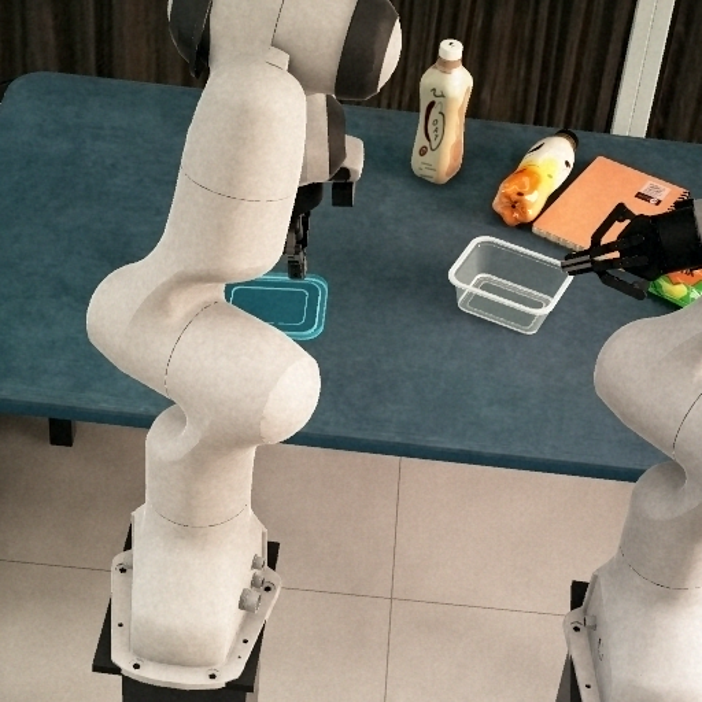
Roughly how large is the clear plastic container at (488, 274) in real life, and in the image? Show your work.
Actual size ≈ 14.4 cm
Opposite edges: (453, 264), (556, 302)
Apparent size = √((556 - 453)² + (302 - 264)²) = 110 px
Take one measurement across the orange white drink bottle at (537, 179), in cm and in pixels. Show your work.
Actual size ≈ 6.0 cm
Opposite edges: (519, 165), (553, 191)
Apparent size = √((553 - 519)² + (191 - 165)²) = 43 px
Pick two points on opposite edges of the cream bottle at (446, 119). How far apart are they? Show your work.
Actual size ≈ 6.5 cm
Opposite edges: (419, 116), (464, 121)
Apparent size = √((464 - 419)² + (121 - 116)²) = 45 px
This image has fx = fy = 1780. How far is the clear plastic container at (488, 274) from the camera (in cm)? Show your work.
Distance from the camera = focal length × actual size / apparent size = 1780 × 14.4 / 110 = 233.0 cm
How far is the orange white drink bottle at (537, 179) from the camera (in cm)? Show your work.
Distance from the camera = focal length × actual size / apparent size = 1780 × 6.0 / 43 = 248.4 cm
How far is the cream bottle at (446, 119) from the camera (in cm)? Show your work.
Distance from the camera = focal length × actual size / apparent size = 1780 × 6.5 / 45 = 257.1 cm
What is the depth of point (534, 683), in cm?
280.0
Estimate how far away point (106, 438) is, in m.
3.135
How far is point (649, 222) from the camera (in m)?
2.203
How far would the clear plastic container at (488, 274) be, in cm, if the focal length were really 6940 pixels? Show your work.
Distance from the camera = focal length × actual size / apparent size = 6940 × 14.4 / 110 = 908.5 cm
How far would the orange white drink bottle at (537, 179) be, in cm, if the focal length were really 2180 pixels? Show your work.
Distance from the camera = focal length × actual size / apparent size = 2180 × 6.0 / 43 = 304.2 cm
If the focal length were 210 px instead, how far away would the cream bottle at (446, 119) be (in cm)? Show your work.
Distance from the camera = focal length × actual size / apparent size = 210 × 6.5 / 45 = 30.3 cm
